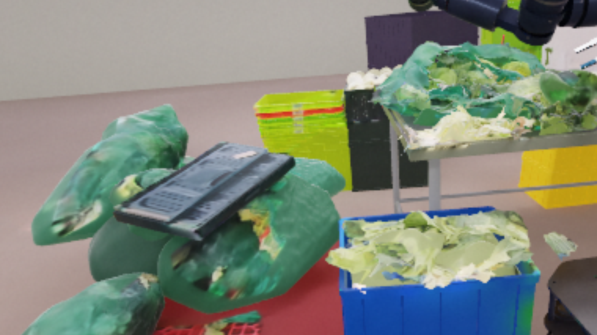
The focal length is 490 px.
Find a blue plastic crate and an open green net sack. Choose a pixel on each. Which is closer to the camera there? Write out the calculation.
Blue plastic crate: at (457, 334), depth ≈ 128.3 cm
Open green net sack: at (462, 60), depth ≈ 206.1 cm
Depths: 128.3 < 206.1
Closer to the camera: blue plastic crate
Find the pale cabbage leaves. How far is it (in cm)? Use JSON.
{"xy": [461, 121], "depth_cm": 157.8}
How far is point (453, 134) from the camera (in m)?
1.522
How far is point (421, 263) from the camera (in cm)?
126.0
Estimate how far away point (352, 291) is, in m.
1.199
